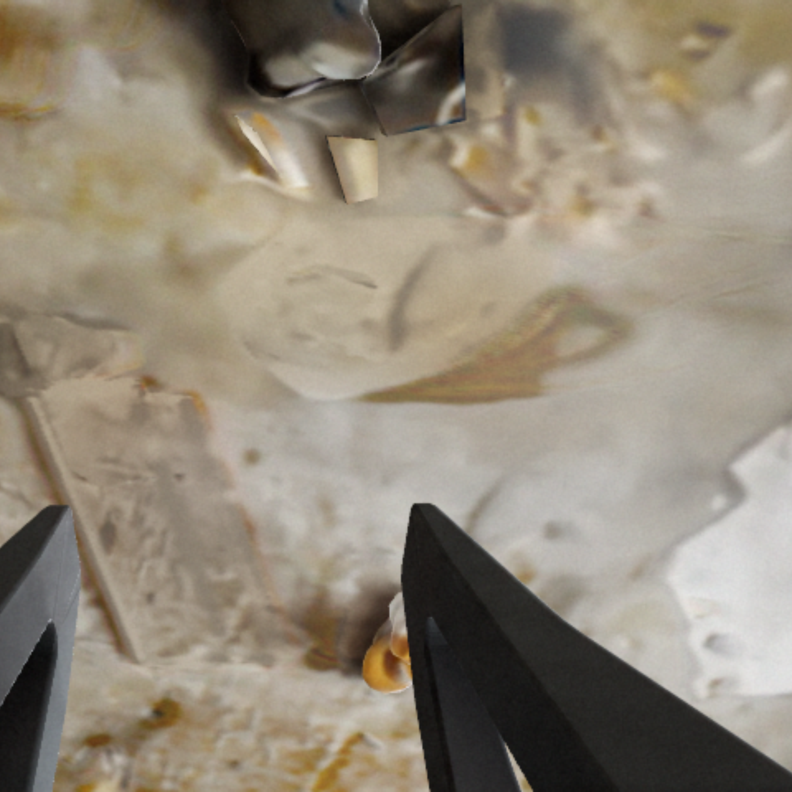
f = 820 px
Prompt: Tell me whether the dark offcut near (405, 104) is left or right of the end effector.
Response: For the dark offcut near (405, 104), it's right.

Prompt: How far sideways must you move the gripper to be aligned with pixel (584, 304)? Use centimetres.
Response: From here, 8.7 centimetres right.

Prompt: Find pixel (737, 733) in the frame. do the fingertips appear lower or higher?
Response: In the frame, the fingertips appear higher than pixel (737, 733).

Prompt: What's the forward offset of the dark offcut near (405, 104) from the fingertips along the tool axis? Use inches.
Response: Approx. 4.0 inches.

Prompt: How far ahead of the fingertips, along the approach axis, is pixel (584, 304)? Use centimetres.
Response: 10.2 centimetres.

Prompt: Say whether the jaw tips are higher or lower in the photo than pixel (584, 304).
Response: The jaw tips are lower in the photo.

